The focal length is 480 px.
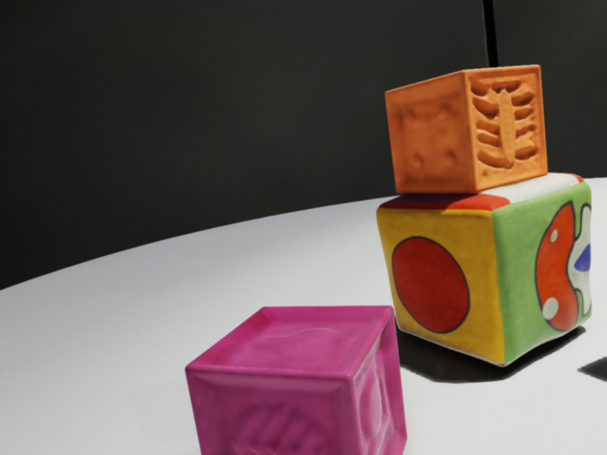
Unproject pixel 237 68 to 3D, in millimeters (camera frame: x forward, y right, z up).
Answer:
(961, -132, 320)

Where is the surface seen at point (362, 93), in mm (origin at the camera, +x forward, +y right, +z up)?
(1070, 132, 299)

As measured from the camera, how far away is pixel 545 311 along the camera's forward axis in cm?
21.5

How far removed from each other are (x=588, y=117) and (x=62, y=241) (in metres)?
1.37

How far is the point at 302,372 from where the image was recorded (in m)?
0.13

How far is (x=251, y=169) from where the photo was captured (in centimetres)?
99.1

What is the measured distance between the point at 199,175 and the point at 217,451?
84.1 cm

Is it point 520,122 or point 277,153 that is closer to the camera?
point 520,122

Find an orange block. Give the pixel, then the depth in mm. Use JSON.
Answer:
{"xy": [454, 109], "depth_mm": 217}

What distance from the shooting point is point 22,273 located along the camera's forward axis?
0.85 meters

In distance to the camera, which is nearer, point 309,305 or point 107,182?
point 309,305

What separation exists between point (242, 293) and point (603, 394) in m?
0.28

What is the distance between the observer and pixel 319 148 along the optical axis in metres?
1.04

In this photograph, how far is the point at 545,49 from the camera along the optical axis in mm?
1254

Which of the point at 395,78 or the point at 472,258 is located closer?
the point at 472,258

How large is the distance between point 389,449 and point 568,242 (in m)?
0.13

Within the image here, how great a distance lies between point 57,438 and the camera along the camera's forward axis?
0.716ft

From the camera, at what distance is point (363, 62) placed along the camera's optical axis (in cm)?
106.4
